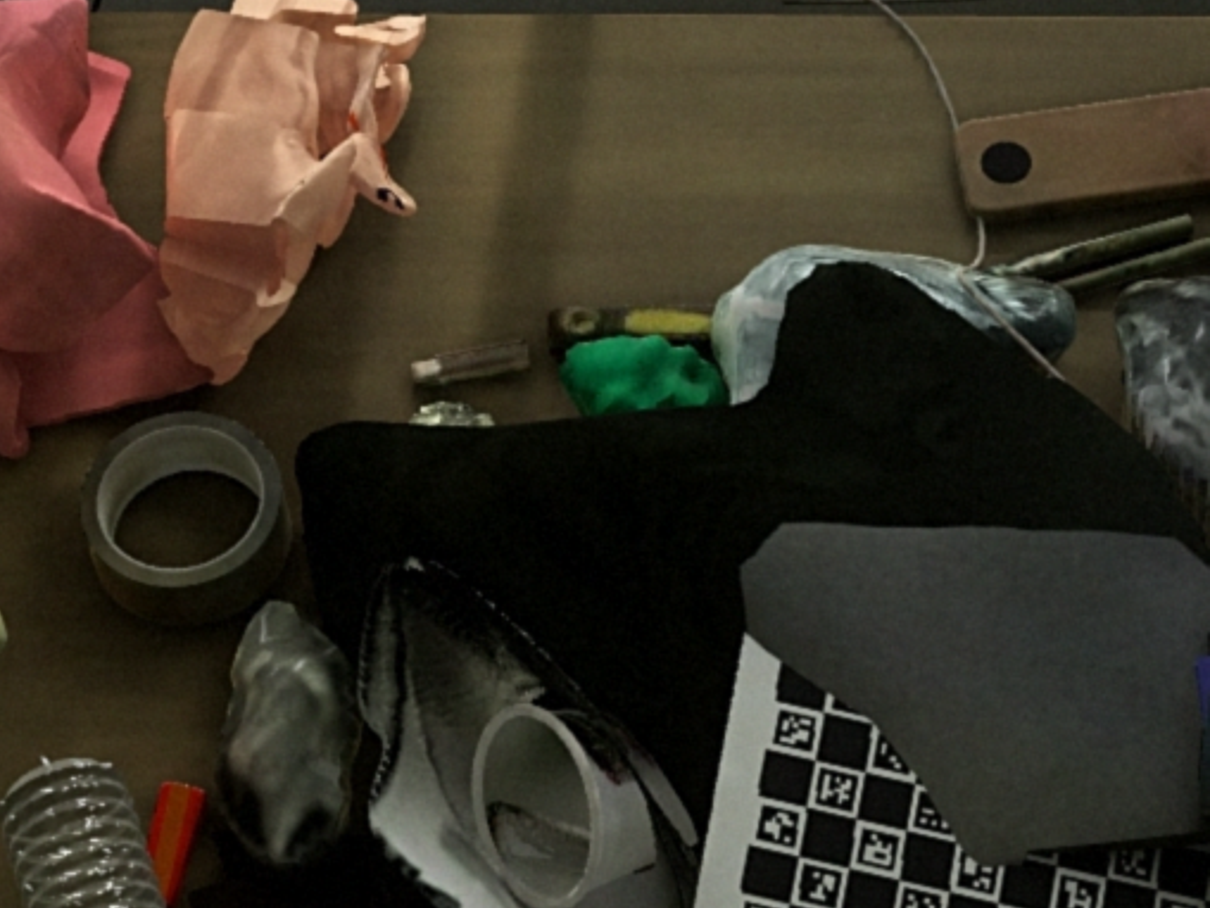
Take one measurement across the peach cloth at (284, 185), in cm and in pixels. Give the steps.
True size ~ 11.4 cm
Edge pixels: (166, 180), (406, 192)
Size in pixels = sqrt((406 - 166)**2 + (192 - 180)**2) = 240 px
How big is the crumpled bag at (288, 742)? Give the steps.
True size ~ 12.2 cm
Edge pixels: (272, 869), (305, 613)
Size in pixels = sqrt((305 - 272)**2 + (869 - 613)**2) = 258 px
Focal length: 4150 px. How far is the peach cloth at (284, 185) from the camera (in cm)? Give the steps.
Distance = focal length * true size / size in pixels = 4150 * 11.4 / 240 = 197.1 cm
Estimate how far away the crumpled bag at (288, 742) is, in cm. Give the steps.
Distance = focal length * true size / size in pixels = 4150 * 12.2 / 258 = 196.2 cm
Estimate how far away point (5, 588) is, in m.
1.962
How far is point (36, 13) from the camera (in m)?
2.015
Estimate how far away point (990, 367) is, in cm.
183.1
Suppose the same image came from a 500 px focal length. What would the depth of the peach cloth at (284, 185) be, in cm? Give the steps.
Distance = focal length * true size / size in pixels = 500 * 11.4 / 240 = 23.8 cm
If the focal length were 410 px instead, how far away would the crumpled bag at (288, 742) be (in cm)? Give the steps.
Distance = focal length * true size / size in pixels = 410 * 12.2 / 258 = 19.4 cm
